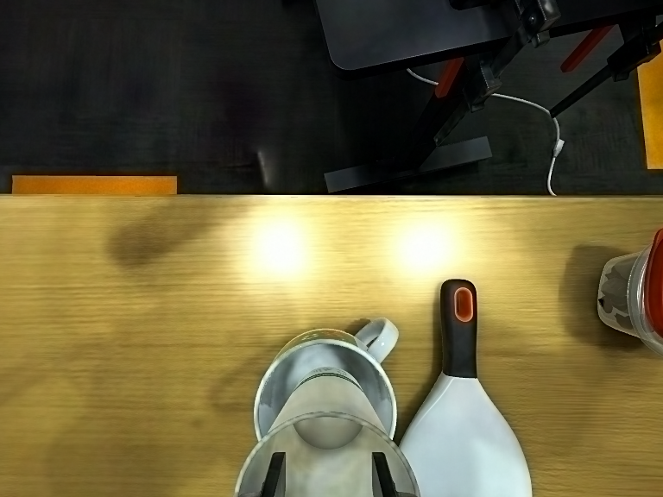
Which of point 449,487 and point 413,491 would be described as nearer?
point 413,491

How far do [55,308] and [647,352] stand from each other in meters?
0.690

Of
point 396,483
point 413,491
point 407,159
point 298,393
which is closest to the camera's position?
point 413,491

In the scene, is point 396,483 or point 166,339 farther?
point 166,339

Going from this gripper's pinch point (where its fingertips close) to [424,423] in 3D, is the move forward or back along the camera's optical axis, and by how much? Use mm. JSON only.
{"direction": "forward", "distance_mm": 132}

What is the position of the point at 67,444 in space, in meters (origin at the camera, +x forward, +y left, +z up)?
(0.307, 0.292, -0.217)

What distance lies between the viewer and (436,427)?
0.953ft

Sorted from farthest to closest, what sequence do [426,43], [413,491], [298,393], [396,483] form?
[426,43], [298,393], [396,483], [413,491]

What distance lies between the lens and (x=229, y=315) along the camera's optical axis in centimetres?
32.5

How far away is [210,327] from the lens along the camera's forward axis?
32.3cm

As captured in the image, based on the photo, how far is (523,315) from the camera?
33.3 cm

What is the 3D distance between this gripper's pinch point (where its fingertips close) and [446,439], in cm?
19.0

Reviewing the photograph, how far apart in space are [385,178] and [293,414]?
0.947m

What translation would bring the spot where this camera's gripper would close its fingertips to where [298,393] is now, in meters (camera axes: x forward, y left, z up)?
(0.022, 0.020, 0.030)

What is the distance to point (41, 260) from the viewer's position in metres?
0.326

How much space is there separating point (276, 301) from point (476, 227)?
0.836 feet

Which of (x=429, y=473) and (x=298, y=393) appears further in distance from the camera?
(x=429, y=473)

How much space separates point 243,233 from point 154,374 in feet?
0.617

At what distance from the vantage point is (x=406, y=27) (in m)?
0.310

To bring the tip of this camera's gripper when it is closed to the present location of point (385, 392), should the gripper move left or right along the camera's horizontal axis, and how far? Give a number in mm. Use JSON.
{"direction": "right", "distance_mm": 51}

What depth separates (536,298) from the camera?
33.6cm

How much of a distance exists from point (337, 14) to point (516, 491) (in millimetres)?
537

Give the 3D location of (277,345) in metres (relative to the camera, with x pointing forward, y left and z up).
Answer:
(0.323, 0.063, -0.112)

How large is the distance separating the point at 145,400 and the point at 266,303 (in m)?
0.171

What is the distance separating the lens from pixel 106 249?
1.080 feet

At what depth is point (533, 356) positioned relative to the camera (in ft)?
1.079

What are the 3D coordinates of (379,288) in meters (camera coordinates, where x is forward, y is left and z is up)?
(0.332, -0.056, -0.048)
